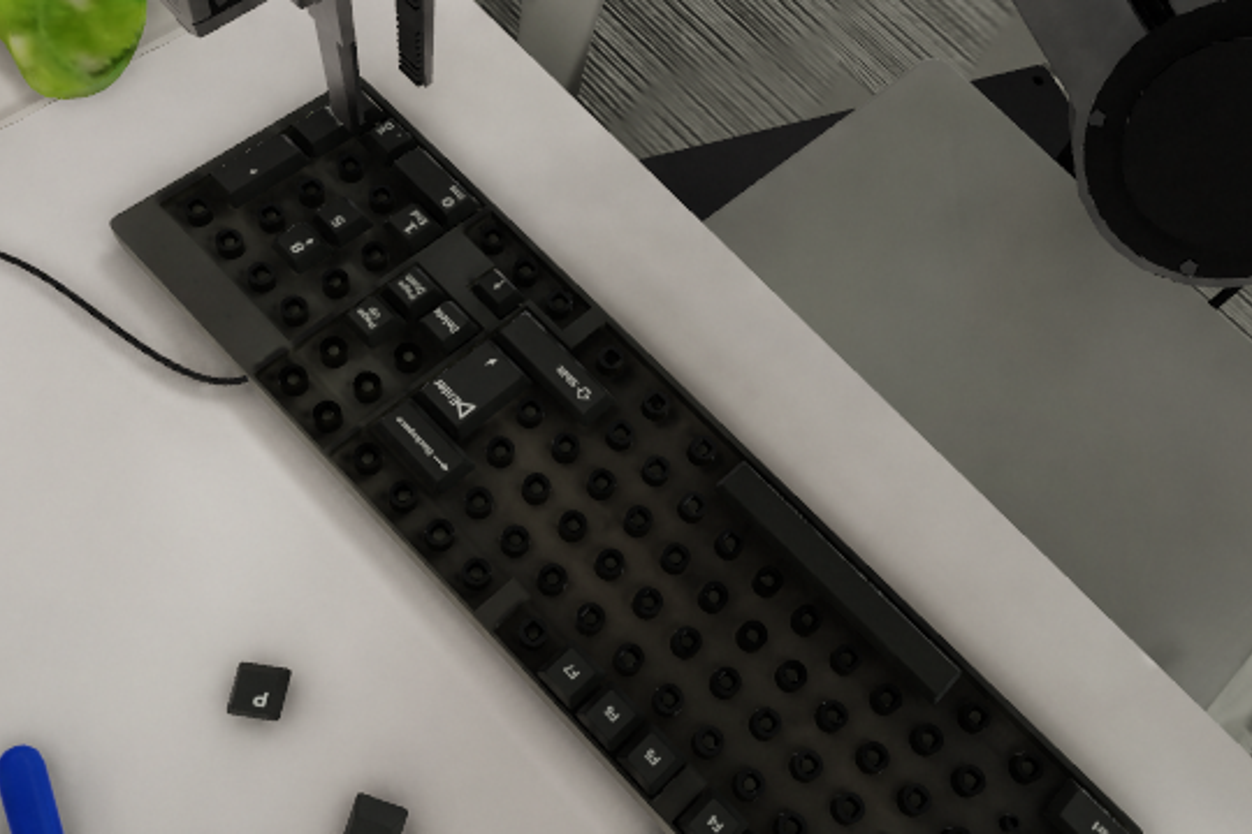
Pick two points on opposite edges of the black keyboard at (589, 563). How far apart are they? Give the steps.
Physical size ≈ 12.8 cm
Endpoints: (501, 656), (723, 426)
Apparent size = √((723 − 501)² + (656 − 426)²) = 320 px
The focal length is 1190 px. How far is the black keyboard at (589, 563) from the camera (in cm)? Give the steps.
Distance from the camera = focal length × physical size / apparent size = 1190 × 12.8 / 320 = 47.6 cm
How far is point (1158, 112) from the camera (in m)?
0.245
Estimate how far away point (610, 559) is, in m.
0.445
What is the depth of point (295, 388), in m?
0.452
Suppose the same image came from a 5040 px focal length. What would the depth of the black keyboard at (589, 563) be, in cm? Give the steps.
Distance from the camera = focal length × physical size / apparent size = 5040 × 12.8 / 320 = 201.6 cm
